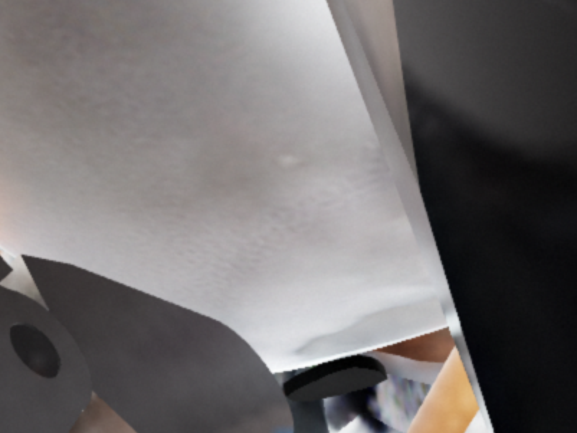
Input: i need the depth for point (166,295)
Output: approx. 150 millimetres
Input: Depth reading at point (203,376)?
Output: approx. 94 millimetres
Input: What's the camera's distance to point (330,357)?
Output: approx. 179 millimetres
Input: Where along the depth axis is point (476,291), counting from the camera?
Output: approx. 32 millimetres
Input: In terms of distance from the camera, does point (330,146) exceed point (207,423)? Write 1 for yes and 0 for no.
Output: 1
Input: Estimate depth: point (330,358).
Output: approx. 181 millimetres
